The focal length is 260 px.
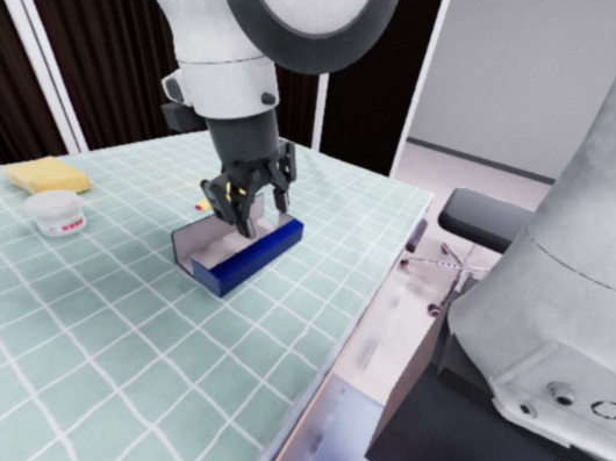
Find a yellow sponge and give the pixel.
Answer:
(62, 173)

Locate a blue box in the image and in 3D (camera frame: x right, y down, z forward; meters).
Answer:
[207, 237], at (-0.141, 0.009, 0.388)

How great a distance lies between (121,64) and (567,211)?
3.265 ft

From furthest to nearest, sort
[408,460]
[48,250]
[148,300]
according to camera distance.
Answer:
[408,460] > [48,250] > [148,300]

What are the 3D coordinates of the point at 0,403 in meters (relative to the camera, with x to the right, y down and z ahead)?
(-0.244, 0.138, 0.232)

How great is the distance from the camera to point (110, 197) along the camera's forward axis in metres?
0.485

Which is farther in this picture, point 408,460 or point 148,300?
point 408,460

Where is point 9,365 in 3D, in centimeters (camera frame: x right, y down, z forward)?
(-26.2, 11.9, 25.5)

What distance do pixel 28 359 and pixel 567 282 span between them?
0.469m

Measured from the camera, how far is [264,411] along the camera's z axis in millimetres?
238

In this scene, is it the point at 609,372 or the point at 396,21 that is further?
the point at 396,21

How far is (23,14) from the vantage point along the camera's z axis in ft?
1.958

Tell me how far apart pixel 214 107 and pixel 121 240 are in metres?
0.271

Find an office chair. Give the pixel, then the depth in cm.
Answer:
(475, 217), 112.5 cm

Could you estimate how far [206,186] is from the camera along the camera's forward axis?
294mm

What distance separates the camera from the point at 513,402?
0.232 m

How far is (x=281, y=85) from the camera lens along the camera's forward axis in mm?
1095

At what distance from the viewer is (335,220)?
50.2cm

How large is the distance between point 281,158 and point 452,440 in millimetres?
431

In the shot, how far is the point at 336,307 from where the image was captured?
33.4 cm

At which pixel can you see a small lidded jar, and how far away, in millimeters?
(57, 227), 385 millimeters
